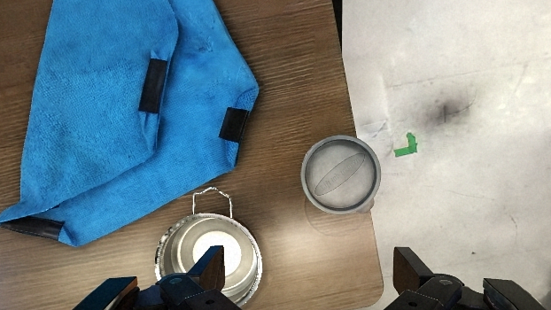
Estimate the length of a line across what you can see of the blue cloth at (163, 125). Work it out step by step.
Physical span ~ 19.3 cm
Edge pixels: (33, 89), (239, 147)
Span in the image = sqrt((239 - 33)**2 + (147 - 89)**2) = 214 px
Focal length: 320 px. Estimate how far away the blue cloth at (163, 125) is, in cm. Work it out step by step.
Depth = focal length * physical span / span in the image = 320 * 19.3 / 214 = 28.9 cm
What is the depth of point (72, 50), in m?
0.293
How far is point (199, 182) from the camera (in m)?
0.316
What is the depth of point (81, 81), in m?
0.298
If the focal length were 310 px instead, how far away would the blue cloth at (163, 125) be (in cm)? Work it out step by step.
Depth = focal length * physical span / span in the image = 310 * 19.3 / 214 = 28.0 cm
